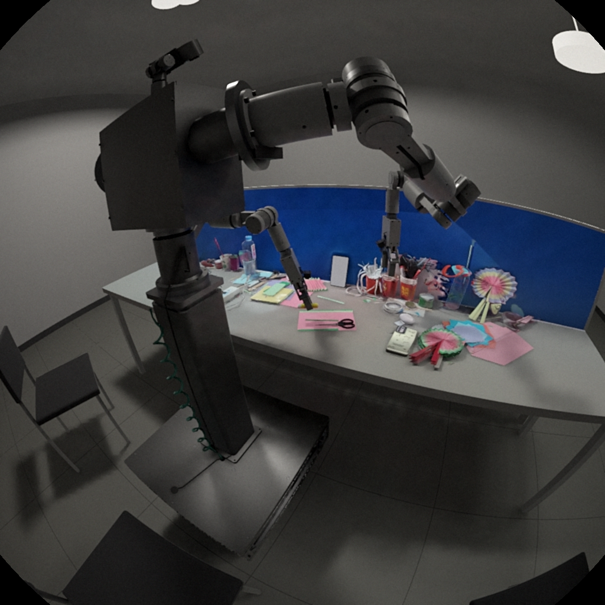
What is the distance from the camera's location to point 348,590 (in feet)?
1.99

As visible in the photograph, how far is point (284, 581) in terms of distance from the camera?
655mm

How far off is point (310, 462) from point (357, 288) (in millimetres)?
775

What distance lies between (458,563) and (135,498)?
1.52m

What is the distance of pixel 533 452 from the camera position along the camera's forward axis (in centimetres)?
98.1

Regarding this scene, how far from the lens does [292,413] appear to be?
3.285 feet

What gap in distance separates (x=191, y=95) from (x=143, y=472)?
3.587 feet

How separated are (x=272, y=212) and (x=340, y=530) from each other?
1279mm

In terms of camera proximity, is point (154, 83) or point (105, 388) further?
point (105, 388)

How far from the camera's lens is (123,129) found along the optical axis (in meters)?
0.39

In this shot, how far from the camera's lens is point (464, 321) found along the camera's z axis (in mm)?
933

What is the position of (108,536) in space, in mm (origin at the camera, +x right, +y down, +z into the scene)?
(-584, 705, 442)

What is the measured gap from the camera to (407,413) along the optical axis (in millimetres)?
1437

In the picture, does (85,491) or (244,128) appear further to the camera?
(85,491)

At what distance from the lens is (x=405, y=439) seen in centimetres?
127.5

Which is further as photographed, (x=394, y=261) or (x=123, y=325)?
(x=123, y=325)

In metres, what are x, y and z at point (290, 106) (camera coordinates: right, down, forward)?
(-0.017, -0.283, 0.320)
